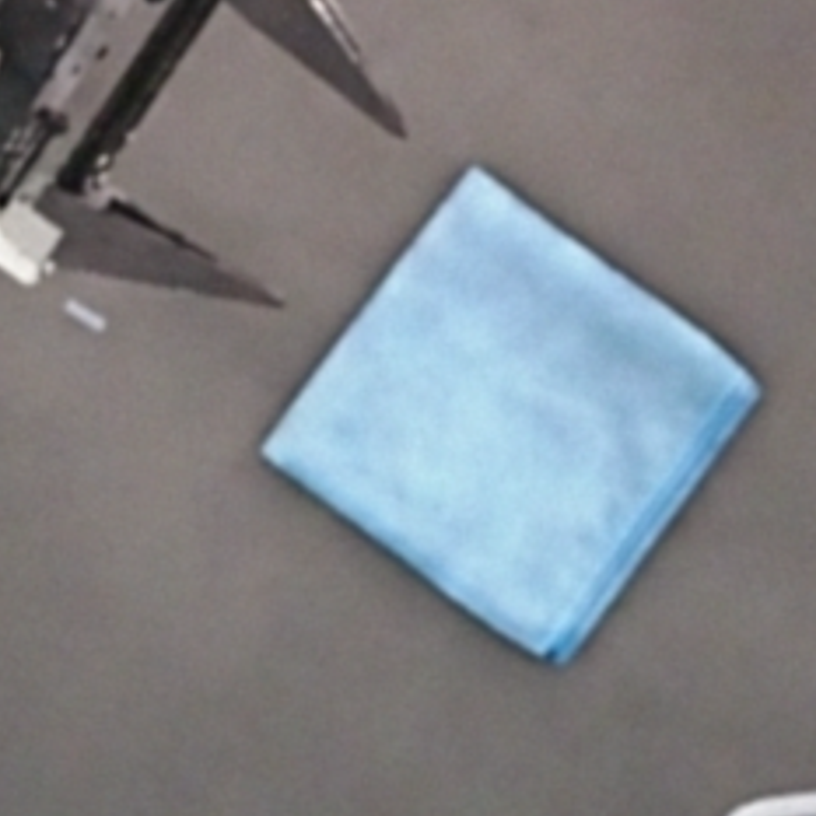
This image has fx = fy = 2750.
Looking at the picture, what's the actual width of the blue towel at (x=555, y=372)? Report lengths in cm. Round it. 16
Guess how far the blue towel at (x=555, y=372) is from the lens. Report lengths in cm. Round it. 118
